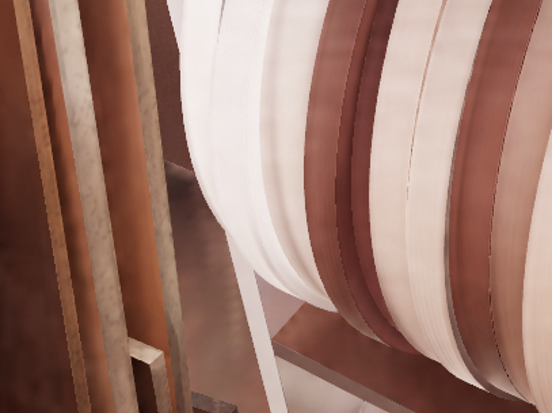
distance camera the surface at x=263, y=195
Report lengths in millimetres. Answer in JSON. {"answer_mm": 856}
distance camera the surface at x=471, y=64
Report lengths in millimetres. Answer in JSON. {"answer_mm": 710}
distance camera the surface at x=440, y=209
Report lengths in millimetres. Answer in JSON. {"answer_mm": 742}
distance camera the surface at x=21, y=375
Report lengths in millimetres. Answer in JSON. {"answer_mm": 1240}
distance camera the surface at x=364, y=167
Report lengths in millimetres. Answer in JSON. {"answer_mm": 784}
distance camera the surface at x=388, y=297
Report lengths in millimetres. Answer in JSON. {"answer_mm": 816}
